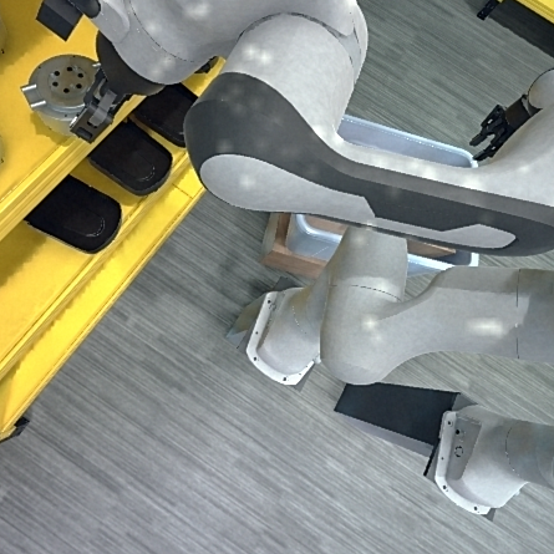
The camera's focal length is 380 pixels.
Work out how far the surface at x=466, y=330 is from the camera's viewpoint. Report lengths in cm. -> 49.0 cm
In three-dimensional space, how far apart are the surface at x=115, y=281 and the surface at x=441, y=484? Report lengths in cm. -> 103.6 cm
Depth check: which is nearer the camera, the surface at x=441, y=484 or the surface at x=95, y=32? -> The surface at x=95, y=32
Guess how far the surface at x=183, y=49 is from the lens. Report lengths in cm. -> 26.3 cm
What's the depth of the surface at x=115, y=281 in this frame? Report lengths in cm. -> 122.3 cm
